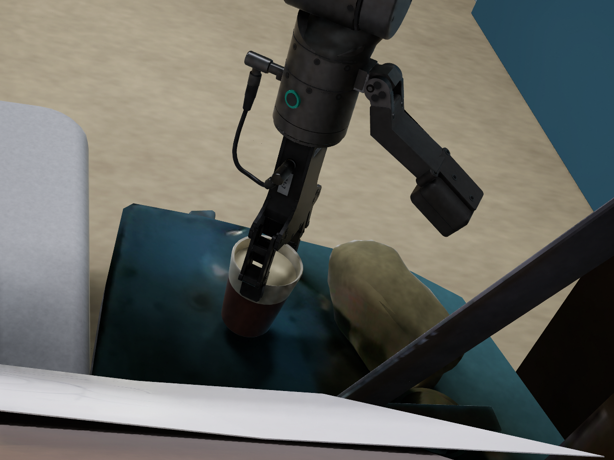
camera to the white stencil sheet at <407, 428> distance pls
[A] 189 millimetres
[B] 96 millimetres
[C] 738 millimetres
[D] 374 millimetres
D
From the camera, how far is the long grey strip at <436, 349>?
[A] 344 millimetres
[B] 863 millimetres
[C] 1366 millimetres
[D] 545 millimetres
D
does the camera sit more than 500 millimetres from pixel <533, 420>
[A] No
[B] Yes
B
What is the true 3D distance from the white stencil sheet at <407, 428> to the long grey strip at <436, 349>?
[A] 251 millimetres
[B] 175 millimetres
B
